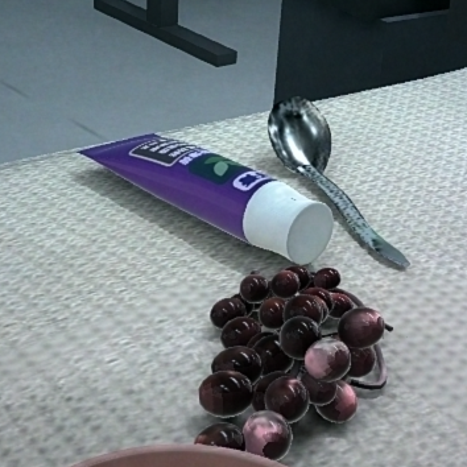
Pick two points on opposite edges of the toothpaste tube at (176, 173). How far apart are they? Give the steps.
Real size ~ 3.4 cm
Edge pixels: (163, 200), (191, 144)
Size in the image = sqrt((191 - 163)**2 + (200 - 144)**2) = 63 px
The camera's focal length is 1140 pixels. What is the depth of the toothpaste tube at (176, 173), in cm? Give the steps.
Depth = focal length * real size / size in the image = 1140 * 3.4 / 63 = 61.5 cm
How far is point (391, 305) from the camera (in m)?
0.52
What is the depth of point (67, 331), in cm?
47.7
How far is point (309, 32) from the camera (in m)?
1.02
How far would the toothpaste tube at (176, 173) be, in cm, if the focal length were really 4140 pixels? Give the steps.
Depth = focal length * real size / size in the image = 4140 * 3.4 / 63 = 223.4 cm
